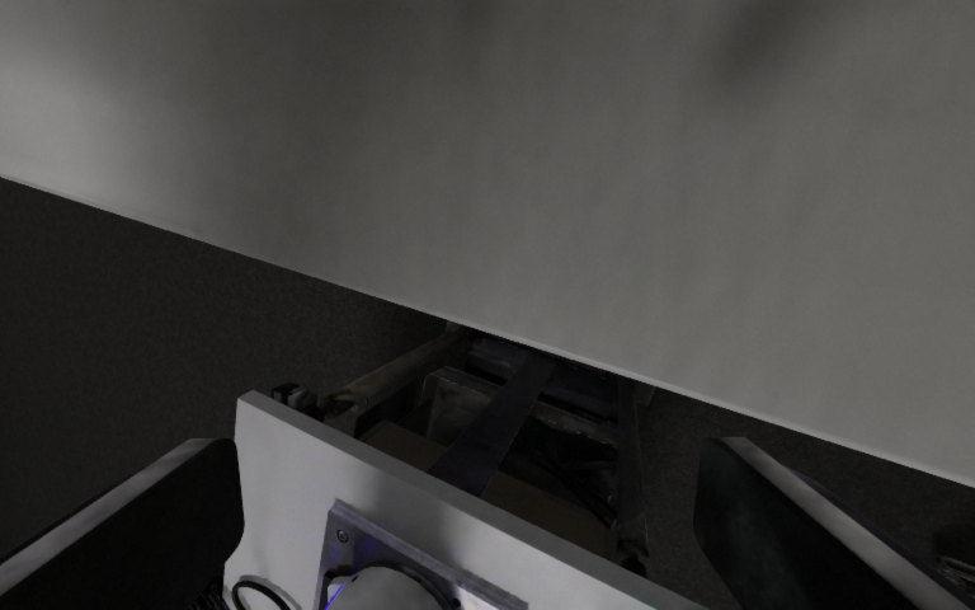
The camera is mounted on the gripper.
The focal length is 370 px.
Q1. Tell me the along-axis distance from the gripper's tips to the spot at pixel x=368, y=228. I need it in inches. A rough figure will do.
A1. 5 inches

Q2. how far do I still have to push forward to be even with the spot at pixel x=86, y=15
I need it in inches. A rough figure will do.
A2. 7 inches

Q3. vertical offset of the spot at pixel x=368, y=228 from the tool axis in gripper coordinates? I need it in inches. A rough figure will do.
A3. 2 inches up

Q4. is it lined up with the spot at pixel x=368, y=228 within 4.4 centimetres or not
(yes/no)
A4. No

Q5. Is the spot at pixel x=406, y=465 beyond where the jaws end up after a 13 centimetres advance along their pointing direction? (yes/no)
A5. Yes

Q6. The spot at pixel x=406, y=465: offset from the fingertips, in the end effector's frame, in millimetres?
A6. 93 millimetres to the left / 221 millimetres down / 317 millimetres forward

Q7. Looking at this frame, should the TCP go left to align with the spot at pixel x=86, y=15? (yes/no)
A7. Yes

